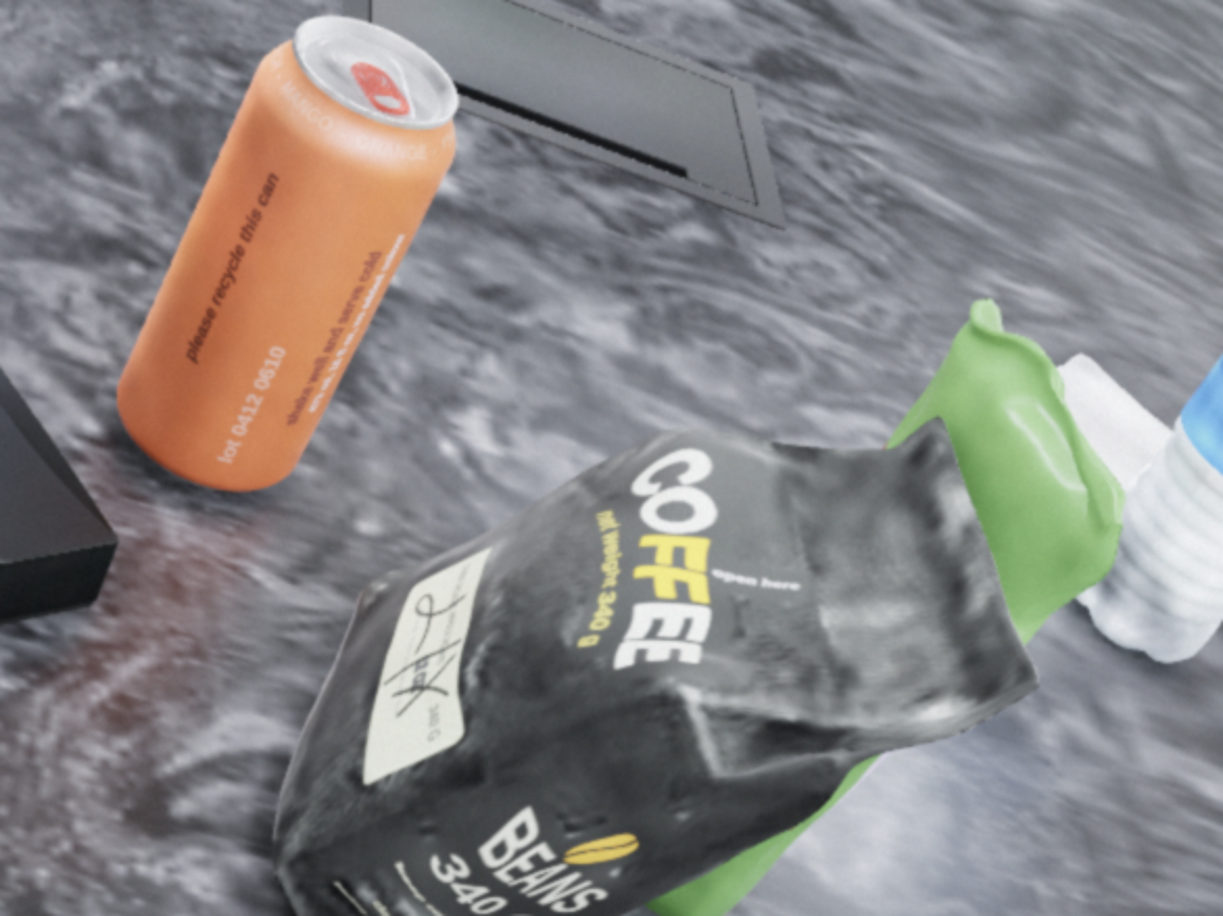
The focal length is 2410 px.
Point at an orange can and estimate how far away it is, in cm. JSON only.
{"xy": [205, 366], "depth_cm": 76.9}
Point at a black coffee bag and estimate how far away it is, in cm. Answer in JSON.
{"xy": [608, 727], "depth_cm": 61.9}
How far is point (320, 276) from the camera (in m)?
0.745
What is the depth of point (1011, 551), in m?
0.676
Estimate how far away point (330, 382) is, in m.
0.788
